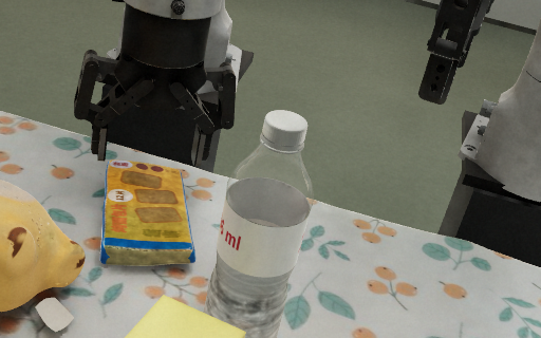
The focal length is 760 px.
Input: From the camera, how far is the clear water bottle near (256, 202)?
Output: 54.5 cm.
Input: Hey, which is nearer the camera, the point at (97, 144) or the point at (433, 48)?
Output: The point at (433, 48).
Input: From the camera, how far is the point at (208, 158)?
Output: 113.2 cm.
